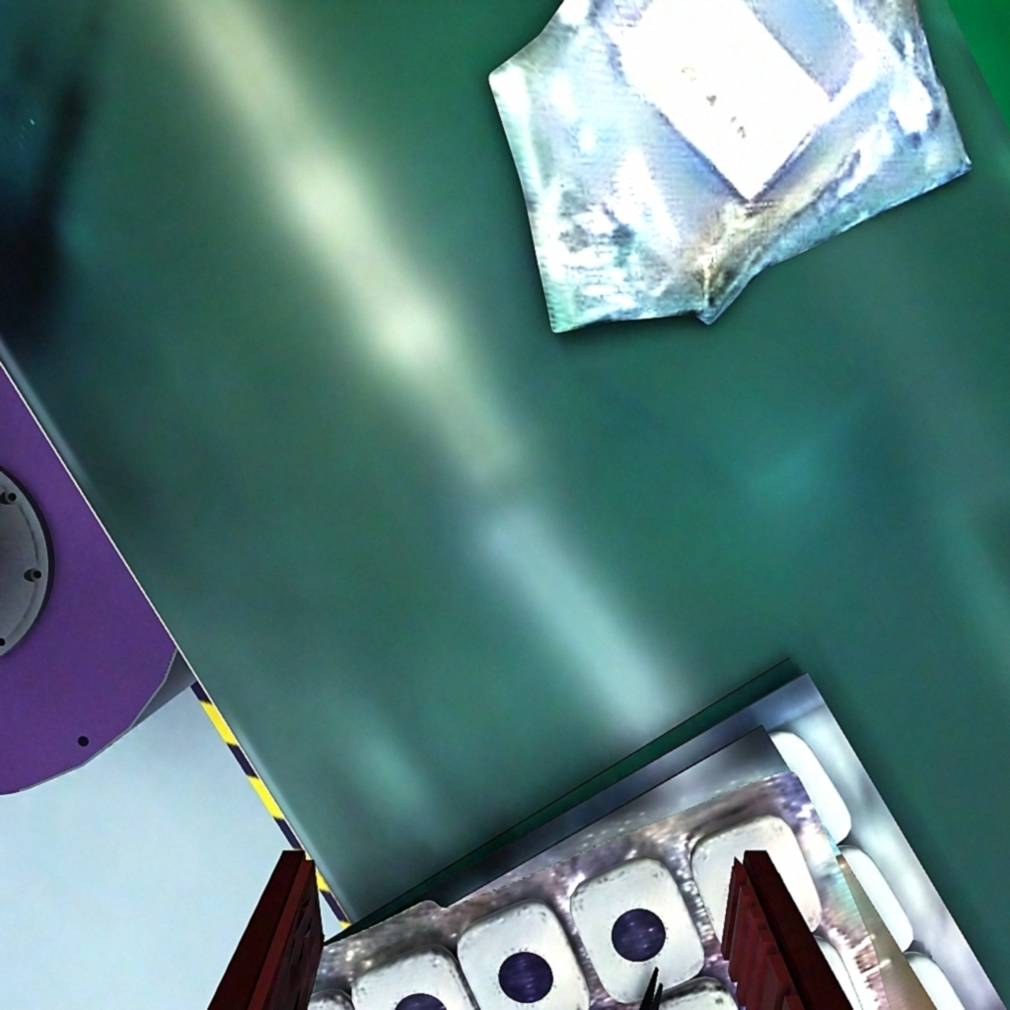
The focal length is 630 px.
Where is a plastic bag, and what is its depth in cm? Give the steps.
Location: (829, 142)
Opposite edges: (522, 191), (942, 84)
Apparent span = sqrt((942 - 522)^2 + (191 - 84)^2) = 433 px
Physical span: about 15.1 cm
Depth = focal length * physical span / apparent span = 630 * 15.1 / 433 = 22.0 cm
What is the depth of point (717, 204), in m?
0.21
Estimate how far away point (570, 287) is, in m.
0.21
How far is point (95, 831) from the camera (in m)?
1.06
